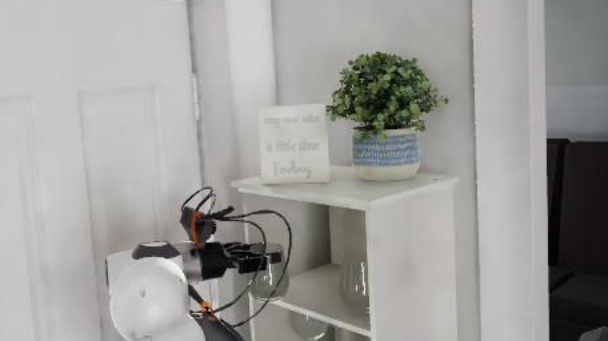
> In the actual world, the white box sign at [304, 129] is how far from the potted plant at [387, 143]? I need it in m.
I'd say 0.18 metres.
> How wide should I open the fingers to get around the white box sign? I need it in m.
I'd say 0.15 metres.
